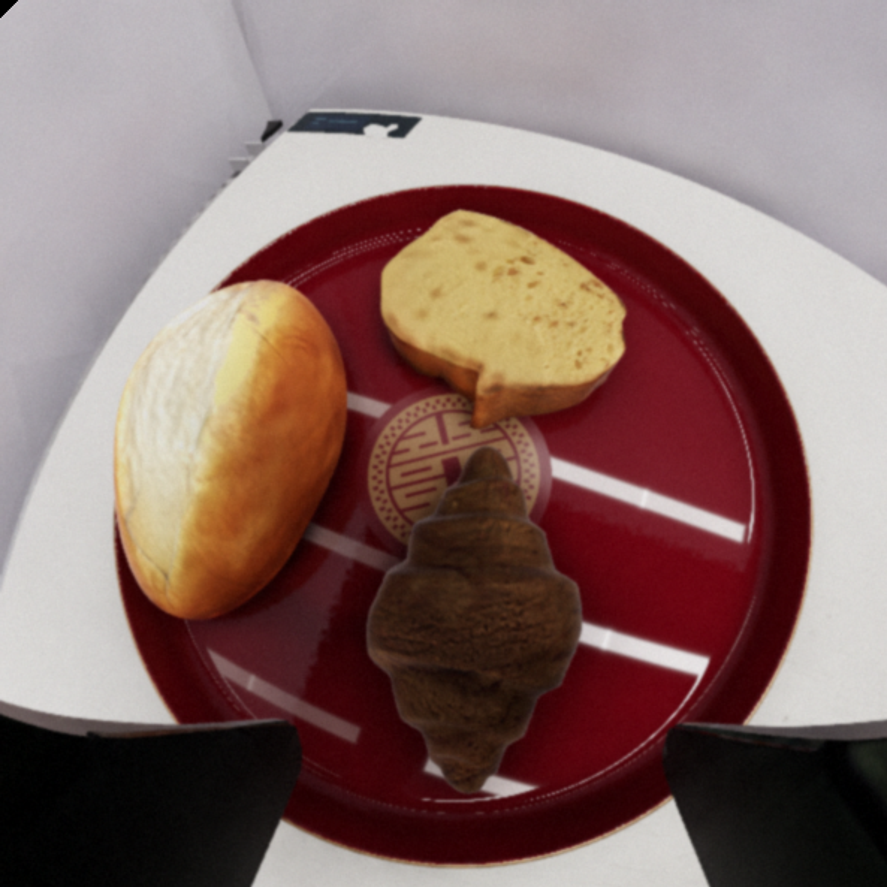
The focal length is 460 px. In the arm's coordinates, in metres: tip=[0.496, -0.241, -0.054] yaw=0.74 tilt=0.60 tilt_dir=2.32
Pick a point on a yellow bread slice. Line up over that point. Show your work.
Yellow bread slice: pixel (516, 323)
Where the gripper would land: (478, 698)
Error right in the image ≈ 0.015 m
Error up in the image ≈ 0.137 m
Image right, in the arm's axes = (cos(yaw), sin(yaw)) = (cos(0.74), sin(0.74)) = (0.738, 0.674)
Image up, in the arm's axes = (-sin(yaw), cos(yaw)) = (-0.674, 0.738)
Move = error right × image right + error up × image up = 0.015 × (0.738, 0.674) + 0.137 × (-0.674, 0.738) = (-0.081, 0.111) m
Target = tip + move = (0.496, -0.241) + (-0.081, 0.111) = (0.415, -0.130) m
Distance to move = √((-0.081)² + 0.111²) = 0.137 m
Lined up before the move (within 0.02 m)? 0.137 ≥ 0.02, so no
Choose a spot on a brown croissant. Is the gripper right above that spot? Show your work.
Brown croissant: pixel (488, 630)
Where the gripper would land: (478, 698)
Error right in the image ≈ 0.003 m
Error up in the image ≈ 0.020 m
Image right, in the arm's axes = (cos(yaw), sin(yaw)) = (cos(0.74), sin(0.74)) = (0.738, 0.674)
Image up, in the arm's axes = (-sin(yaw), cos(yaw)) = (-0.674, 0.738)
Move = error right × image right + error up × image up = 0.003 × (0.738, 0.674) + 0.020 × (-0.674, 0.738) = (-0.011, 0.017) m
Target = tip + move = (0.496, -0.241) + (-0.011, 0.017) = (0.485, -0.224) m
Distance to move = √((-0.011)² + 0.017²) = 0.02025 m
Lined up (within 0.02 m)? 0.02025 ≥ 0.02, so no
